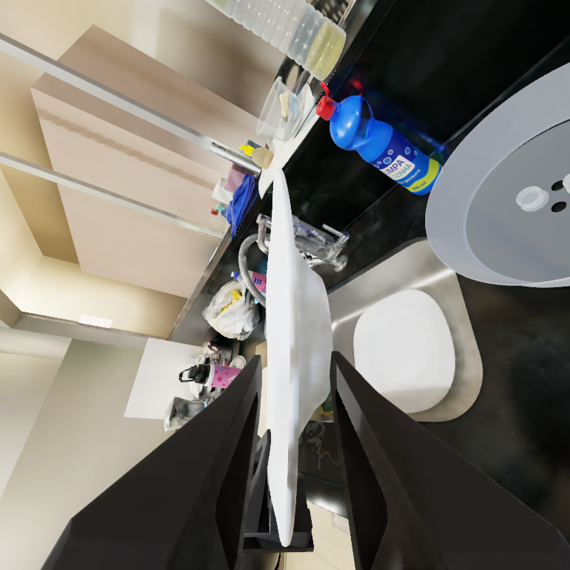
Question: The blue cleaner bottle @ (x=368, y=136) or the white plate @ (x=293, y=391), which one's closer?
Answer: the white plate

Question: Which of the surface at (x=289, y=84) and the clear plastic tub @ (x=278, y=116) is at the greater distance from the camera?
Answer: the surface at (x=289, y=84)

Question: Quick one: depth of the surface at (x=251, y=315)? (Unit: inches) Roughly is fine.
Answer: 43 inches

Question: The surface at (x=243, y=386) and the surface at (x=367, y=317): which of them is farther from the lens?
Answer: the surface at (x=367, y=317)

